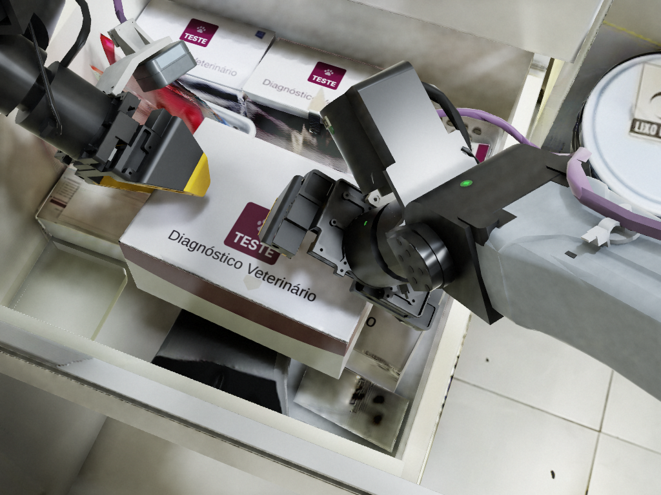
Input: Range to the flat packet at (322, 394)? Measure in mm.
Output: 704
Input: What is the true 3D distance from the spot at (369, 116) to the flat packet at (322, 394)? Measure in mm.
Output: 400
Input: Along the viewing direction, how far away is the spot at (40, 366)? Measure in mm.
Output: 541
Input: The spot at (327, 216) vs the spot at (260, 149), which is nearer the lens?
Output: spot at (327, 216)
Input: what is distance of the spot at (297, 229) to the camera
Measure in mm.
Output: 500
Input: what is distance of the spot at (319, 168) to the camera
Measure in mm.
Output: 617
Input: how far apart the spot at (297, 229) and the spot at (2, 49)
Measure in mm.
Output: 239
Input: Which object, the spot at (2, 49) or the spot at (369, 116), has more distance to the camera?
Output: spot at (2, 49)
